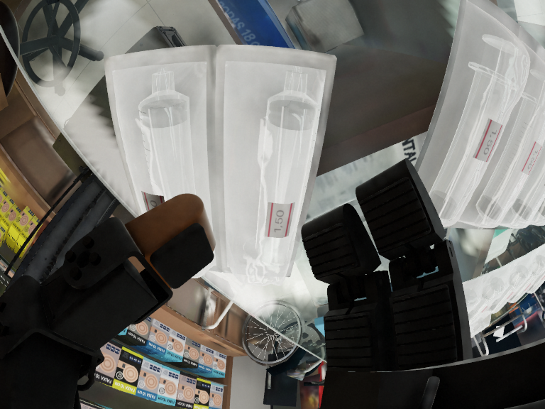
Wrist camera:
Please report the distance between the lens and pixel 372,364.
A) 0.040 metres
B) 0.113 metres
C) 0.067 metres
C)
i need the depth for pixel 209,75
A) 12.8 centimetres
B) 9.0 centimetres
B)
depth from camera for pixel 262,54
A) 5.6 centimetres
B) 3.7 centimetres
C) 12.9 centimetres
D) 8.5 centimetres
D)
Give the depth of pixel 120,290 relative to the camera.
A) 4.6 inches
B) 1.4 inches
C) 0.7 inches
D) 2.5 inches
D)
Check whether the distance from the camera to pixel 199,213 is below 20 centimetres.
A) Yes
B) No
A)
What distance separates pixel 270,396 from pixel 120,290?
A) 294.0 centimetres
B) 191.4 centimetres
B)
